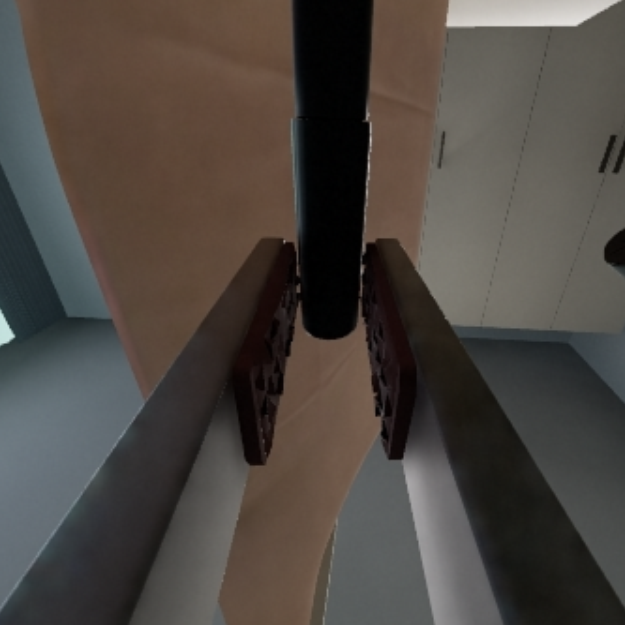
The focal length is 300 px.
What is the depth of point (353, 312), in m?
0.070
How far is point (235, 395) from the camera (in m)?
0.033
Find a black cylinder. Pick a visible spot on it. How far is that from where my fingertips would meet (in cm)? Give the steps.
Where the fingertips would meet: at (329, 274), depth ≈ 7.2 cm
Black cylinder: at (327, 188), depth ≈ 5.5 cm
Ahead = object depth − fingertip depth = 5.5 − 7.2 = -1.7 cm
Right of the fingertips ≈ 0.1 cm
Down from the fingertips ≈ -1.6 cm
Straight-line distance = √(ahead² + right² + down²) = √((-1.7)² + 0.1² + (-1.6)²) = 2.3 cm
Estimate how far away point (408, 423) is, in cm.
3.7
